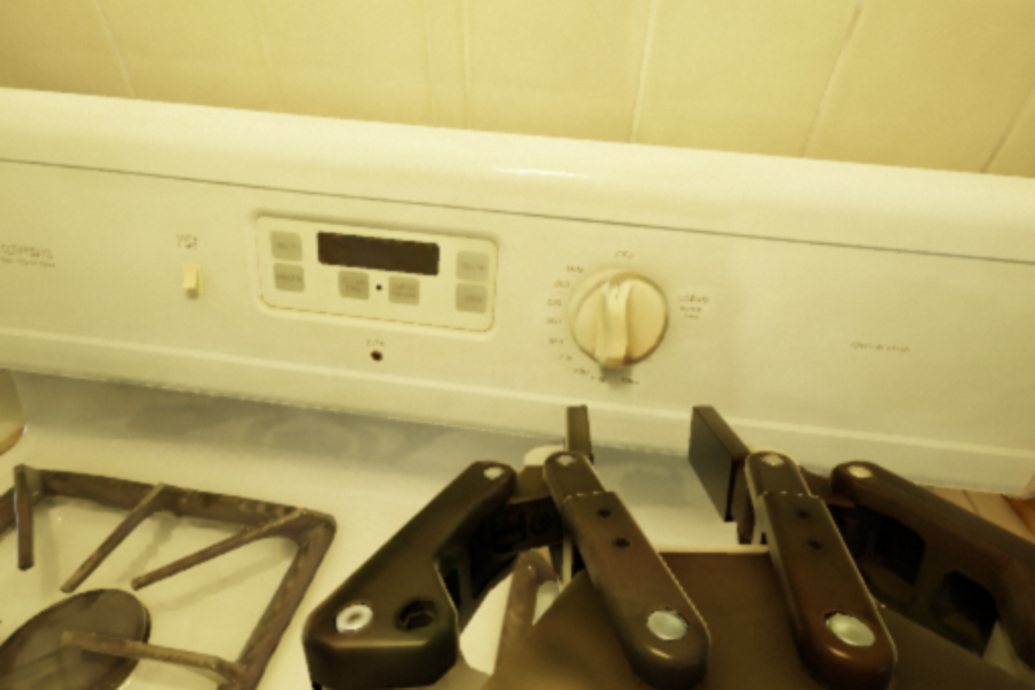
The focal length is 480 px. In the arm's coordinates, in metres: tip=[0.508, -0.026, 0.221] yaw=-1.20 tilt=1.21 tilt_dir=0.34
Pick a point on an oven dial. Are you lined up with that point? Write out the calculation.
Oven dial: at (626, 326)
Going straight down, the gripper lands at: (571, 674)
Error right in the image ≈ 0.009 m
Error up in the image ≈ 0.088 m
Image right, in the arm's axes = (cos(yaw), sin(yaw)) = (cos(-1.20), sin(-1.20)) = (0.362, -0.932)
Image up, in the arm's axes = (-sin(yaw), cos(yaw)) = (0.932, 0.362)
Move = error right × image right + error up × image up = 0.009 × (0.362, -0.932) + 0.088 × (0.932, 0.362) = (0.085, 0.023) m
Goal = tip + move = (0.508, -0.026) + (0.085, 0.023) = (0.593, -0.003) m
Distance to move = √(0.085² + 0.023²) = 0.088 m
Lined up (within 0.02 m)? 0.088 ≥ 0.02, so no
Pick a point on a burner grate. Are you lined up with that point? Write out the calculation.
Burner grate: at (17, 502)
Going straight down, the gripper lands at: (571, 674)
Error right in the image ≈ -0.397 m
Error up in the image ≈ 0.076 m
Image right, in the arm's axes = (cos(yaw), sin(yaw)) = (cos(-1.20), sin(-1.20)) = (0.362, -0.932)
Image up, in the arm's axes = (-sin(yaw), cos(yaw)) = (0.932, 0.362)
Move = error right × image right + error up × image up = -0.397 × (0.362, -0.932) + 0.076 × (0.932, 0.362) = (-0.073, 0.398) m
Goal = tip + move = (0.508, -0.026) + (-0.073, 0.398) = (0.435, 0.372) m
Distance to move = √((-0.073)² + 0.398²) = 0.405 m
Lined up (within 0.02 m)? 0.405 ≥ 0.02, so no
